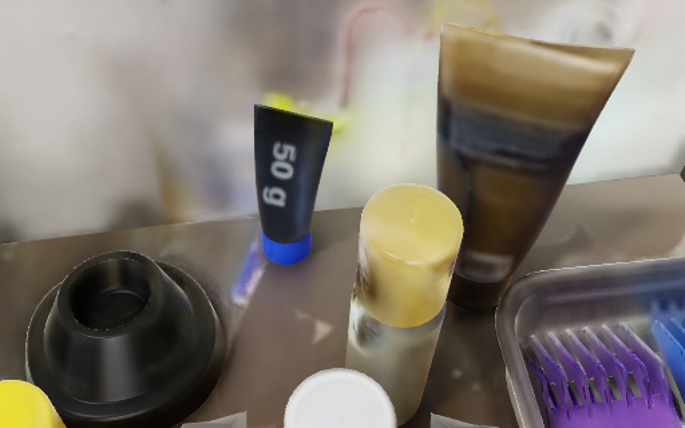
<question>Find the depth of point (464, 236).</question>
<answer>approximately 315mm</answer>
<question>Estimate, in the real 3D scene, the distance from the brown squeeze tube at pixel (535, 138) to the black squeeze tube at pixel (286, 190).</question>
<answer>approximately 104mm</answer>
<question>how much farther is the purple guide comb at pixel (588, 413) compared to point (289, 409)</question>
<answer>approximately 73mm</answer>
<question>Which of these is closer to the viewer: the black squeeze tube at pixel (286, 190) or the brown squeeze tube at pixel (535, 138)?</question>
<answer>the brown squeeze tube</answer>
